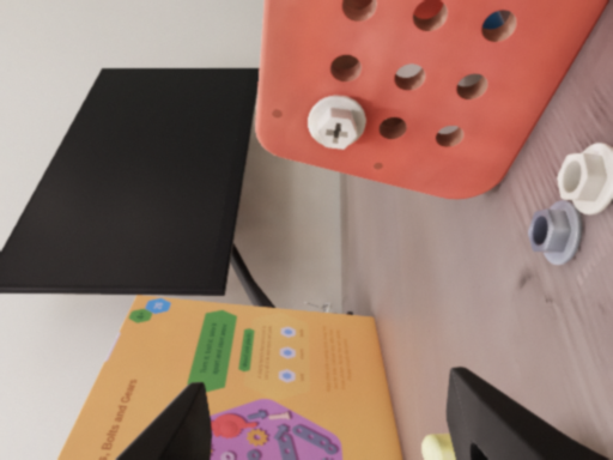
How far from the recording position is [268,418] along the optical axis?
50.1 centimetres

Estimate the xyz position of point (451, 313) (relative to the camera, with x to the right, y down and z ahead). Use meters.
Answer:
(0.113, 0.065, 0.399)

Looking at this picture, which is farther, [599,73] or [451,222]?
[451,222]

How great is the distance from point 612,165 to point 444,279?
0.213 metres

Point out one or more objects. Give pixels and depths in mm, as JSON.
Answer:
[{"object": "grey nut", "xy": [564, 227], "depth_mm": 247}, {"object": "white nut", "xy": [586, 176], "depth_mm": 223}, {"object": "white bolt", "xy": [328, 127], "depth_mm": 282}]

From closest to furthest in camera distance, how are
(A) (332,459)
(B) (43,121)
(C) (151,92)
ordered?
1. (A) (332,459)
2. (C) (151,92)
3. (B) (43,121)

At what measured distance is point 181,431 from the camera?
0.085 meters

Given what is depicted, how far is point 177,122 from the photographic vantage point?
3.399 feet

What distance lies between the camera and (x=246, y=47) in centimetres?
146.9

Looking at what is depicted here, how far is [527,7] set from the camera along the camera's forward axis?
0.799 feet

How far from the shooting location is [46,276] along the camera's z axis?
0.782 meters

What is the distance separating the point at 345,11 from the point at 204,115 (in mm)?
840

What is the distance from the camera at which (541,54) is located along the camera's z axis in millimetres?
262

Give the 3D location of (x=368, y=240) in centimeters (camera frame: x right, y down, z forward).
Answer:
(9.1, 1.5, 75.7)

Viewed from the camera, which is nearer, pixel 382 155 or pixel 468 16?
pixel 468 16

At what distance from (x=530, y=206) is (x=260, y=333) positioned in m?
0.388

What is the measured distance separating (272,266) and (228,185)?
197mm

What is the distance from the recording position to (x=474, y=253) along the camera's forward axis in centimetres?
36.7
